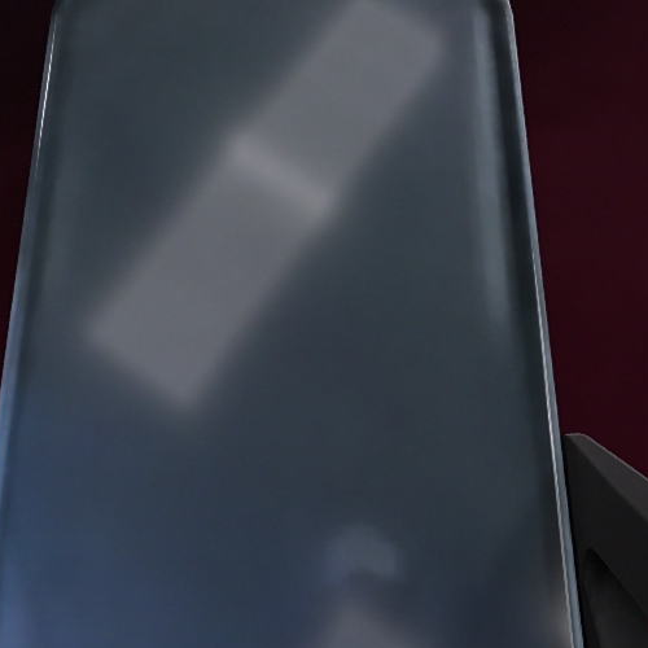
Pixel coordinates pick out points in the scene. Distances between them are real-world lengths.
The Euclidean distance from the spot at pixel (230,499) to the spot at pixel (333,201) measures 4.4 cm.
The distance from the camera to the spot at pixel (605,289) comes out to 16.2 cm.
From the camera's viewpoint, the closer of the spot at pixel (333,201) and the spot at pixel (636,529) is the spot at pixel (636,529).
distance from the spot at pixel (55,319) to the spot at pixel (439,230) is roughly 5.5 cm
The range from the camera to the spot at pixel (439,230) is 10.6 cm.
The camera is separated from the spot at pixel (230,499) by 9.4 cm.
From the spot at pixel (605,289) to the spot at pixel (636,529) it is 9.6 cm.
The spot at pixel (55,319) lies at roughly 10.1 cm from the camera.
